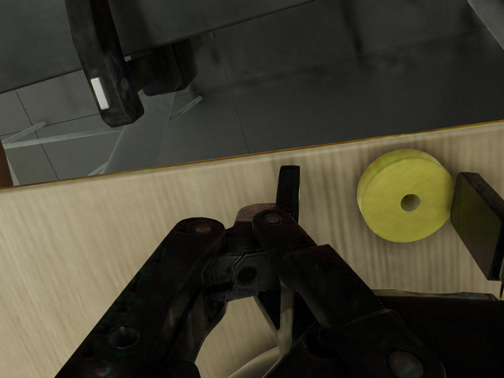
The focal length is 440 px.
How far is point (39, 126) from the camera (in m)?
1.26
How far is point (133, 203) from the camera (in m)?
0.18
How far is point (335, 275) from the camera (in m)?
0.09
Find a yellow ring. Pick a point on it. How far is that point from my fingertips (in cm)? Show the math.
Where the fingertips would meet: pixel (373, 186), depth ≈ 17.0 cm
Yellow ring: pixel (414, 216), depth ≈ 16.9 cm
Forward = object depth − fingertip depth = 16.9 − 17.0 = -0.1 cm
Right of the fingertips ≈ 1.6 cm
Down from the fingertips ≈ 1.2 cm
Distance = √(forward² + right² + down²) = √((-0.1)² + 1.6² + 1.2²) = 2.0 cm
